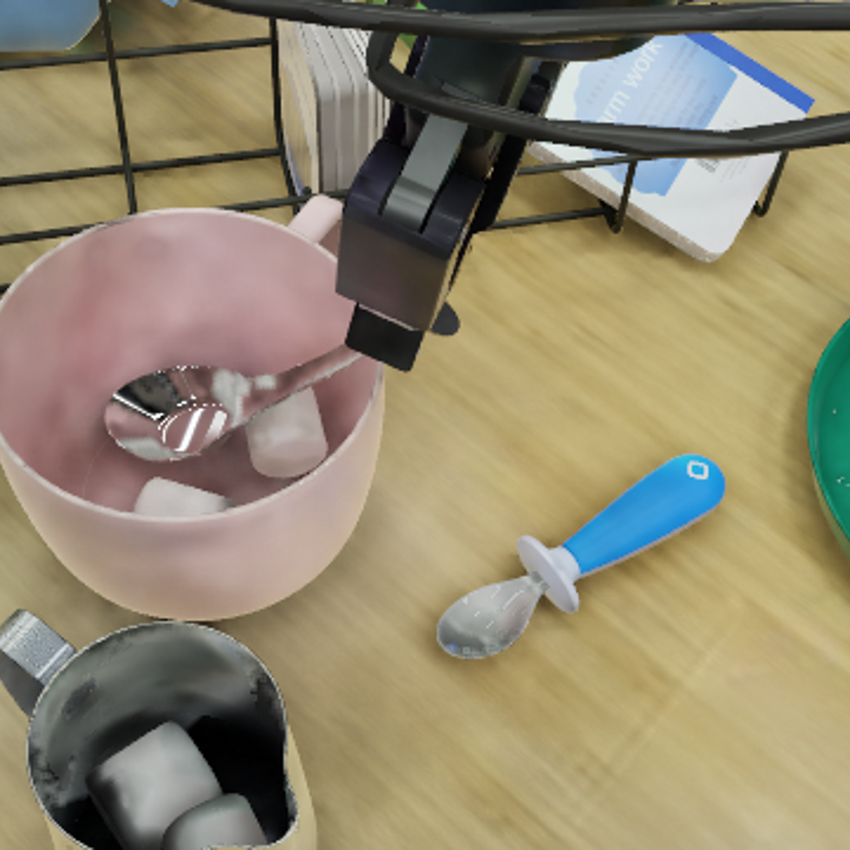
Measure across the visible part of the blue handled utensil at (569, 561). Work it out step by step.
Physical size ≈ 12.1 cm
Edge pixels: (437, 633), (724, 479)
Apparent size = √((724 − 437)² + (633 − 479)²) = 326 px
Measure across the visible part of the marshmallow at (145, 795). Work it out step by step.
Physical size ≈ 3.4 cm
Edge pixels: (106, 822), (203, 757)
Apparent size = √((203 − 106)² + (822 − 757)²) = 117 px
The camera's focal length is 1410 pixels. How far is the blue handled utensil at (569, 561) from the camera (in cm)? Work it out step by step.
Distance from the camera = focal length × physical size ÷ apparent size = 1410 × 12.1 ÷ 326 = 52.3 cm
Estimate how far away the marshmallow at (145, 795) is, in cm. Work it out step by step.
Distance from the camera = focal length × physical size ÷ apparent size = 1410 × 3.4 ÷ 117 = 41.0 cm
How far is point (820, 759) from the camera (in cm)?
47.7
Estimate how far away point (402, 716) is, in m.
0.474
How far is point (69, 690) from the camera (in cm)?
39.4
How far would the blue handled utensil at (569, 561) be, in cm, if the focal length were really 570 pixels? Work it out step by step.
Distance from the camera = focal length × physical size ÷ apparent size = 570 × 12.1 ÷ 326 = 21.2 cm
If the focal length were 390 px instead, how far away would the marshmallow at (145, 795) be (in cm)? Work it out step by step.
Distance from the camera = focal length × physical size ÷ apparent size = 390 × 3.4 ÷ 117 = 11.3 cm
